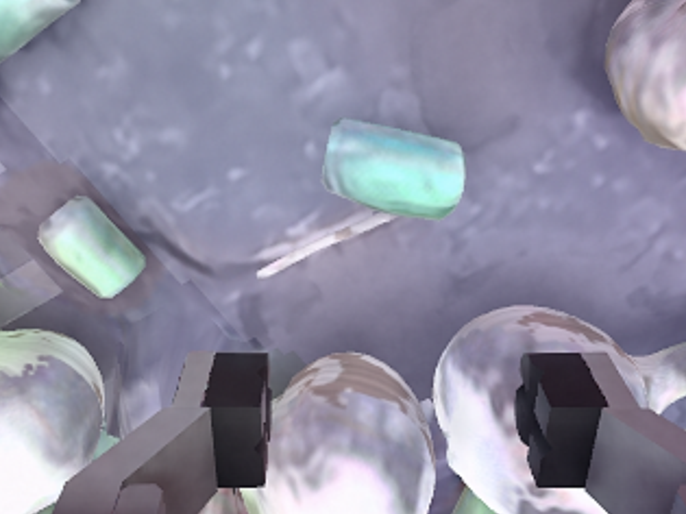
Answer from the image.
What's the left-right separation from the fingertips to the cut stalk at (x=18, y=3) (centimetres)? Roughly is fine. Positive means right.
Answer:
-8
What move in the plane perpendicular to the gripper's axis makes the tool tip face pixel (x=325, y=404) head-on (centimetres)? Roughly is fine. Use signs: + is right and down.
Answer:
(-1, 3)
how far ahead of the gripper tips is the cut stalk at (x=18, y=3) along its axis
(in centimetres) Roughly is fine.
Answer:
6
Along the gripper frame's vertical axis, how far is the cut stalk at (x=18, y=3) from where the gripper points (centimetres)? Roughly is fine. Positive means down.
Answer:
-6
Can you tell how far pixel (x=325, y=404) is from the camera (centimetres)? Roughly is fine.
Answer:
17
